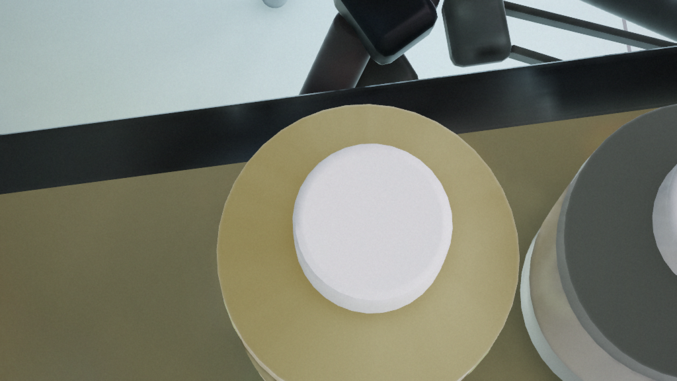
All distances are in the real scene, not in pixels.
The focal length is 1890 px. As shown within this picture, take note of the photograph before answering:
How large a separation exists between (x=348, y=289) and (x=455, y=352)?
52 mm

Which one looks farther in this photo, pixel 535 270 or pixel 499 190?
pixel 535 270

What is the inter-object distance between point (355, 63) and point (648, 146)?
6.70 inches

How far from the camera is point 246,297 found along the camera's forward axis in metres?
0.458

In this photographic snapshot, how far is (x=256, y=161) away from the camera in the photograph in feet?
1.534

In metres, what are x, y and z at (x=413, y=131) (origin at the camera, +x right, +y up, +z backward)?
(0.018, 0.014, -0.464)

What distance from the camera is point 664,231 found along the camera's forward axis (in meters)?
0.425

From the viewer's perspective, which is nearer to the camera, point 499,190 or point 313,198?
point 313,198

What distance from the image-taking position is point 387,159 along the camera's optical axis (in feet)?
1.375

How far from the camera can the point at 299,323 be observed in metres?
0.449

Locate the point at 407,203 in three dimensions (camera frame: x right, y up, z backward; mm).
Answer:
(15, -3, -417)

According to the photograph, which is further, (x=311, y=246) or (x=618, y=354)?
(x=618, y=354)

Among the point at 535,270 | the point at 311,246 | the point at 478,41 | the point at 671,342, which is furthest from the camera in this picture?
the point at 478,41

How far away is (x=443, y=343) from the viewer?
0.452m

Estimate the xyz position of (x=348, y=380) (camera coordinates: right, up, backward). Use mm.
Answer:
(2, -46, -454)

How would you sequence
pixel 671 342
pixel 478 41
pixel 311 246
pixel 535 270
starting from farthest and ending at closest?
pixel 478 41 → pixel 535 270 → pixel 671 342 → pixel 311 246

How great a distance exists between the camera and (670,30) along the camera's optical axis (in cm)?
68.5

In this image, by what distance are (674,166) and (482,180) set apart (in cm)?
4.7

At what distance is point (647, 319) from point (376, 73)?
0.276 metres

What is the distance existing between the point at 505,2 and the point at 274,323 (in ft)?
0.995

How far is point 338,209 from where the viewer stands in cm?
41.7

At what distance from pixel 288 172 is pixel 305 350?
4.3 cm

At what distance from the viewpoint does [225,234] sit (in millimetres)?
464
